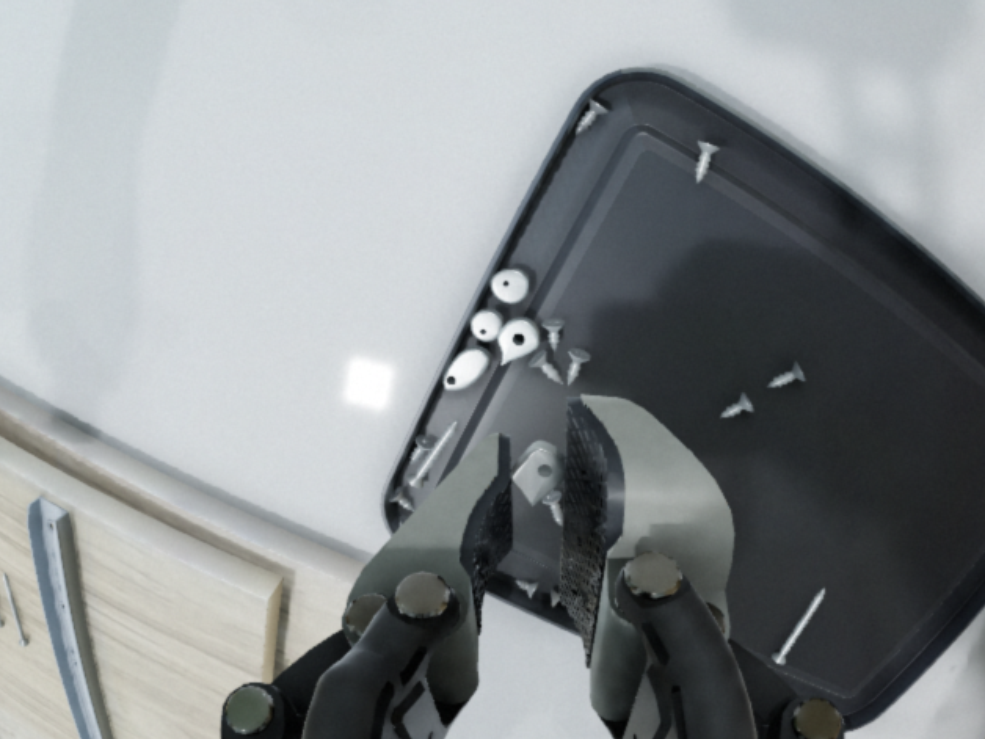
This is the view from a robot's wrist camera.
- Determine if the end effector, advanced 10 cm along its pointing direction, would still be short of the silver cam fitting at pixel [461, 366].
- No
- If the jaws kept going straight ahead, would they pass within 1 cm of the silver cam fitting at pixel [461, 366]?
- No
